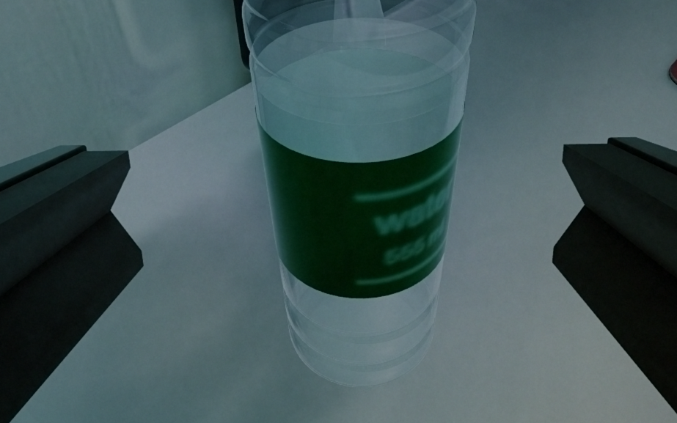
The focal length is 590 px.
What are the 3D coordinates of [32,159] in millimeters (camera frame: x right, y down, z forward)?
(-46, -8, 89)

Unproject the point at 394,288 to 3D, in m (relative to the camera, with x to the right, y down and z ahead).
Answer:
(0.018, 0.024, 0.187)

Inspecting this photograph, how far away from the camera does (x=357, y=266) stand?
0.177 meters

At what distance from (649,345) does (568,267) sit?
0.026 m

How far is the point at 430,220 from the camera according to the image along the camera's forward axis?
0.175 m

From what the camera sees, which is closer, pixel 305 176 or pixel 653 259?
pixel 653 259

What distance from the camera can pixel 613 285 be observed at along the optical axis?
3.21 inches

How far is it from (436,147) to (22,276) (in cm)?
10.8

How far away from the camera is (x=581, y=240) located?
9.5 centimetres

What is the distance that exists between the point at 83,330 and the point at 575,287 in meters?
0.073

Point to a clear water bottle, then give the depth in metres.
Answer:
(371,308), 0.191 metres

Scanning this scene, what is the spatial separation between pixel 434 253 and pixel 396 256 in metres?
0.018

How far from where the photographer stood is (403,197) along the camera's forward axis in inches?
6.33

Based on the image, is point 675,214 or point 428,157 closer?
point 675,214

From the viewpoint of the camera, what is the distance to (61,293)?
0.080m

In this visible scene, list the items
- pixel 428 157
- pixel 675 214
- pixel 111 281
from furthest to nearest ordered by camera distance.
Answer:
pixel 428 157, pixel 111 281, pixel 675 214

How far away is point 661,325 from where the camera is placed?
0.070m

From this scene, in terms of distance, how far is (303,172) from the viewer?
0.518 feet
